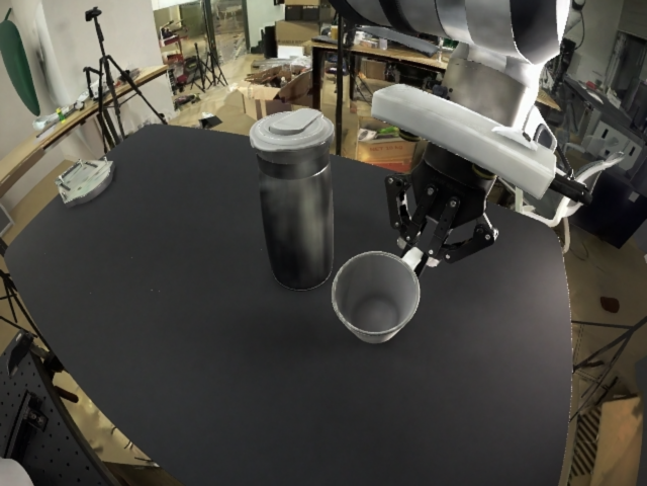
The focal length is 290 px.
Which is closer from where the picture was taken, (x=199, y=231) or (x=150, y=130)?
(x=199, y=231)

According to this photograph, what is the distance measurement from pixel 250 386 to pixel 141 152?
0.743 meters

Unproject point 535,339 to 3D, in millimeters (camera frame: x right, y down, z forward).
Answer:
(336, 153, 355)

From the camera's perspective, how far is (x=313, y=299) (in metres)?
0.414

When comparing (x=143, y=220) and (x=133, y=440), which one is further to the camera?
(x=143, y=220)

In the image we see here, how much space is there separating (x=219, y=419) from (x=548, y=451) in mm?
448

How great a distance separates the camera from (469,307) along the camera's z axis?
1.315ft

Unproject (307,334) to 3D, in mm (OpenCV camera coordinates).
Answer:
(-21, 124, 377)

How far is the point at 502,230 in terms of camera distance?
51.0 cm

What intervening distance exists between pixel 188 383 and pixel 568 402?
0.556m

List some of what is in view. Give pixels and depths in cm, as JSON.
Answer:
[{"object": "white mug", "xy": [392, 293], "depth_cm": 35.3}, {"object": "metal flask", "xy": [307, 264], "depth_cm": 37.6}, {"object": "slotted plate", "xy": [96, 180], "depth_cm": 59.4}, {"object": "grey lid", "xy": [291, 127], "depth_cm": 26.5}]

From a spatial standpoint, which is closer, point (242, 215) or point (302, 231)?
point (302, 231)

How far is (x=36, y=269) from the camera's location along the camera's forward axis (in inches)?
16.75

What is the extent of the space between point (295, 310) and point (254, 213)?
0.220 m

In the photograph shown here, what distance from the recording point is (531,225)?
1.715 ft

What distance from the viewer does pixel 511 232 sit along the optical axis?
507 mm

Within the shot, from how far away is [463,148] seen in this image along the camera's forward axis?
0.162 meters

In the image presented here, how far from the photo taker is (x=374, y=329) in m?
0.365
